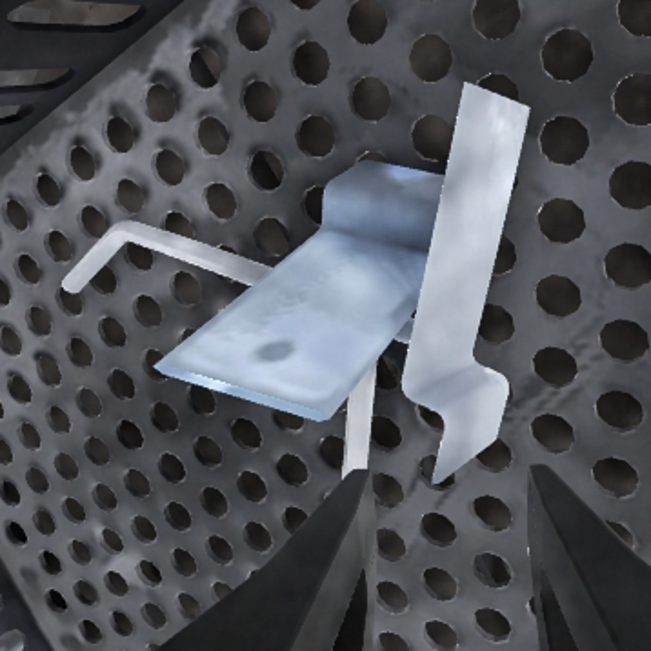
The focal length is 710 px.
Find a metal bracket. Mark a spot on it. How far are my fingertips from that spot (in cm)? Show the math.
Where the fingertips would meet: pixel (450, 498), depth ≈ 11.1 cm
Metal bracket: pixel (480, 164), depth ≈ 11.2 cm
Forward = object depth − fingertip depth = 11.2 − 11.1 = 0.1 cm
Right of the fingertips ≈ 0.5 cm
Down from the fingertips ≈ -5.2 cm
Total distance = √(forward² + right² + down²) = √(0.1² + 0.5² + (-5.2)²) = 5.2 cm
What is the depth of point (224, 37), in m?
0.15
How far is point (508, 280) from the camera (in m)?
0.14
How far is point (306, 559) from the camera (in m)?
0.08
